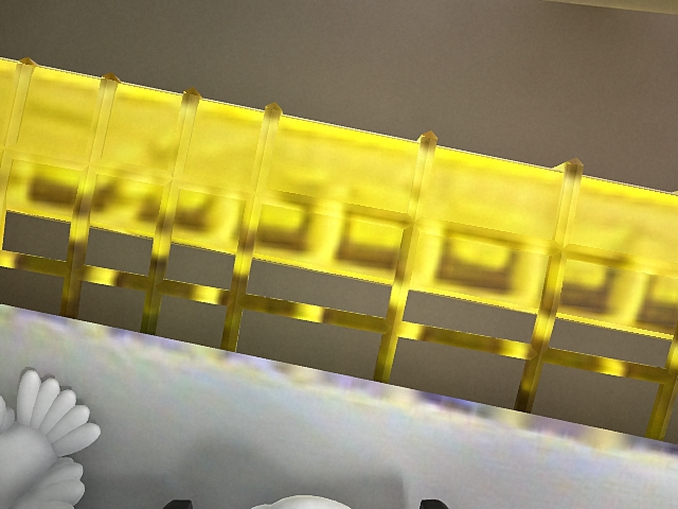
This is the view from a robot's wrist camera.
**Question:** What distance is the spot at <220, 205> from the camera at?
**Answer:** 10.9 cm

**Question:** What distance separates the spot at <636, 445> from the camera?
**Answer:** 10.9 cm

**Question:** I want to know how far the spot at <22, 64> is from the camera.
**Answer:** 10.8 cm

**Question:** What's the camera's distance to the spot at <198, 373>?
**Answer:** 10.8 cm

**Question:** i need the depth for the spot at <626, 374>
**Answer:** 11.0 cm

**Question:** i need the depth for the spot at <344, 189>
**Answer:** 11.0 cm

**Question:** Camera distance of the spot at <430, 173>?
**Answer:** 10.9 cm

